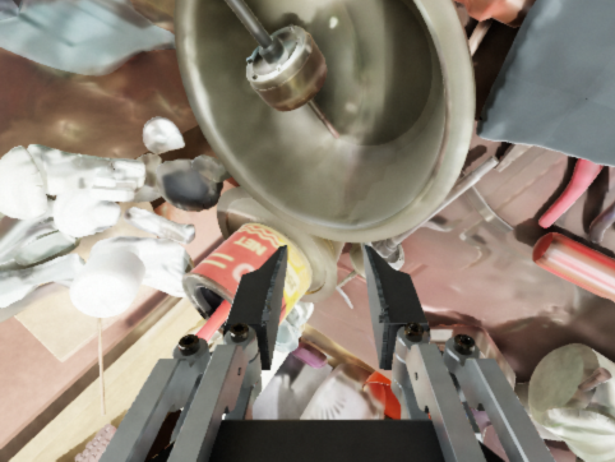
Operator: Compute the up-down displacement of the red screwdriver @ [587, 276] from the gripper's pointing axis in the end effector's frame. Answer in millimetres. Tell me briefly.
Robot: 38mm down relative to the gripper axis.
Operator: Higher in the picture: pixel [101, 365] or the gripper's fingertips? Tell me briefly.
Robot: In the picture, the gripper's fingertips appear higher than pixel [101, 365].
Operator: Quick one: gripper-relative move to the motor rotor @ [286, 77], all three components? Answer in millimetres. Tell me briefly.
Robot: The move is 23mm to the left, 73mm up and 67mm forward.
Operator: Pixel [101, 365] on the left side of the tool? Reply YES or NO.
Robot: YES
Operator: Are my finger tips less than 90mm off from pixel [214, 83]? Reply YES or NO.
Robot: NO
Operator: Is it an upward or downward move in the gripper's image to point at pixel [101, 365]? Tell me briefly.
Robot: Down, in the camera frame.
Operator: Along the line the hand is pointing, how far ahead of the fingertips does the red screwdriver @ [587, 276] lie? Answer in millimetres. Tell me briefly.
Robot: The red screwdriver @ [587, 276] is 32mm ahead.
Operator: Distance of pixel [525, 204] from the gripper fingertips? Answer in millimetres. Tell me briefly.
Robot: Estimated at 152mm.
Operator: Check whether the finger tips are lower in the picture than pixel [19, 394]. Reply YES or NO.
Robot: NO.
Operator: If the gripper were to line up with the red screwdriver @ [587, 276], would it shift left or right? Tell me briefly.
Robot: Right, I think.
